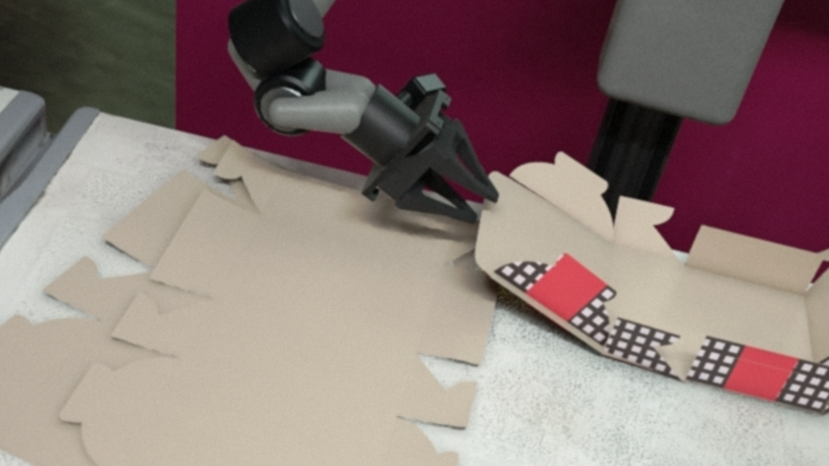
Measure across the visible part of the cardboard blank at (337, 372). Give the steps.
Actual size ≈ 29.6 cm
Opposite edges: (129, 305), (469, 415)
Apparent size = √((469 − 129)² + (415 − 305)²) = 357 px
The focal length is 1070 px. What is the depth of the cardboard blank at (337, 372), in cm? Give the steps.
Distance from the camera = focal length × actual size / apparent size = 1070 × 29.6 / 357 = 88.7 cm
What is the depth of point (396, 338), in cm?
93.4
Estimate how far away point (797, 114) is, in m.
1.901
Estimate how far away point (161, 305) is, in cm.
90.0
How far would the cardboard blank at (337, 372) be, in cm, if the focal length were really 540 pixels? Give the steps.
Distance from the camera = focal length × actual size / apparent size = 540 × 29.6 / 357 = 44.8 cm
